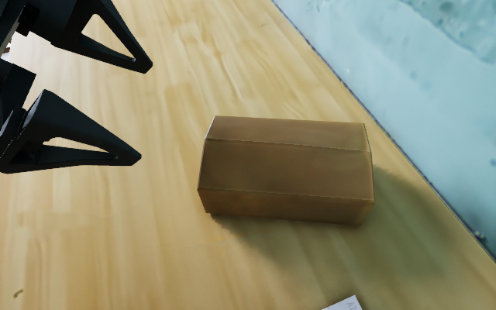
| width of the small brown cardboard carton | 9.7 cm |
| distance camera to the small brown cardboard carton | 26.6 cm |
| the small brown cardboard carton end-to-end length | 14.8 cm |
